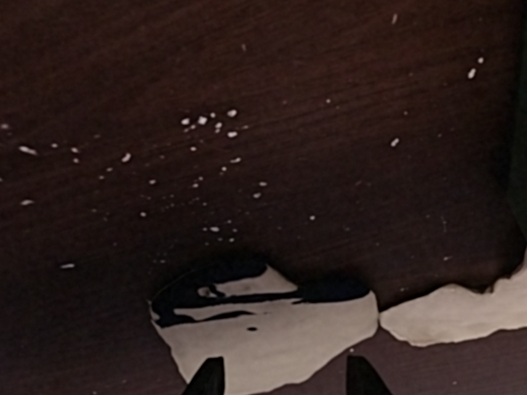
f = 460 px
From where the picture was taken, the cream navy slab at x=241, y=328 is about 35.6 cm away.
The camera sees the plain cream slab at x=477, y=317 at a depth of 39.6 cm.
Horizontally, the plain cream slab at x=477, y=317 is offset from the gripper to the right.
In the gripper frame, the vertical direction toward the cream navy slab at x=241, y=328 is down.
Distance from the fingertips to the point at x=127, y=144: 14.5 cm.
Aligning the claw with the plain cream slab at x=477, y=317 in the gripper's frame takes 17.2 cm to the right and 15.9 cm down.
